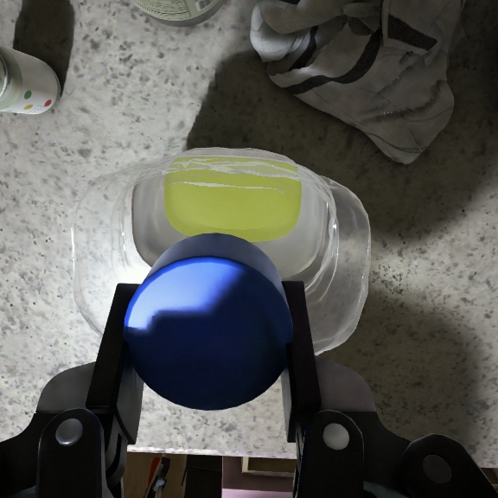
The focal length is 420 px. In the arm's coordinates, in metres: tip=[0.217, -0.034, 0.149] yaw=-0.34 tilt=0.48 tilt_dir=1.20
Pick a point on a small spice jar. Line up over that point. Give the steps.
Small spice jar: pixel (40, 96)
Going straight down, the gripper lands at: (223, 190)
Error right in the picture ≈ -0.142 m
Error up in the picture ≈ 0.071 m
Picture right, in the arm's axes = (cos(yaw), sin(yaw)) = (cos(-0.34), sin(-0.34)) = (0.943, -0.333)
Picture up, in the arm's axes = (-sin(yaw), cos(yaw)) = (0.333, 0.943)
Move = error right * picture right + error up * picture up = -0.142 * (0.943, -0.333) + 0.071 * (0.333, 0.943) = (-0.110, 0.114) m
New position = tip + move = (0.217, -0.034) + (-0.110, 0.114) = (0.107, 0.080) m
Length of the move = sqrt((-0.110)^2 + 0.114^2) = 0.158 m
Lined up already (within 0.02 m)? 0.158 >= 0.02, so no
